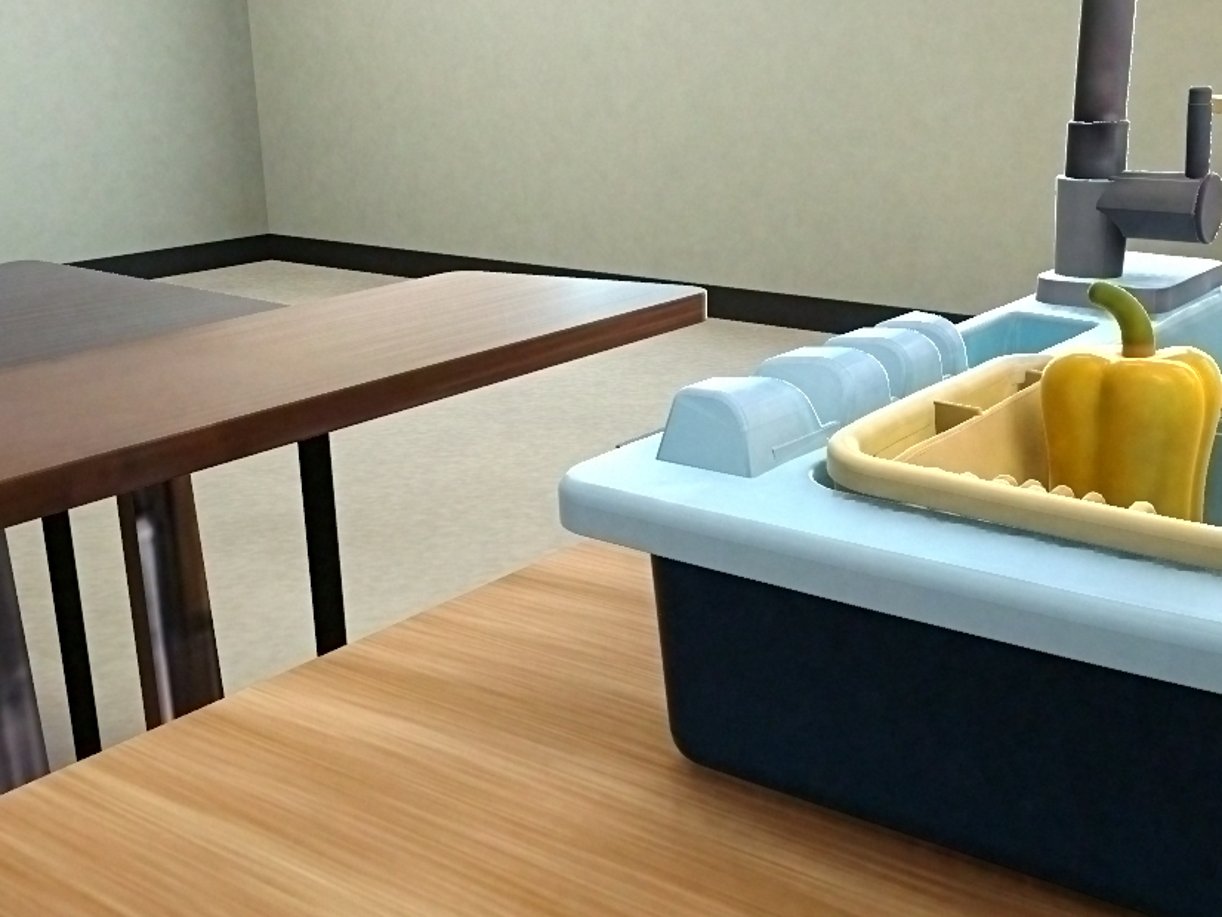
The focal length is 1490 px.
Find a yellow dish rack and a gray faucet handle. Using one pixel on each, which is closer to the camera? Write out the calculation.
Yellow dish rack: pixel (984, 422), depth ≈ 38.6 cm
Gray faucet handle: pixel (1202, 107), depth ≈ 52.9 cm
Depths: 38.6 < 52.9
Closer: yellow dish rack
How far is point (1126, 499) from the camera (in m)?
0.379
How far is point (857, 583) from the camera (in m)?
0.314
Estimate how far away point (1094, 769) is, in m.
0.320
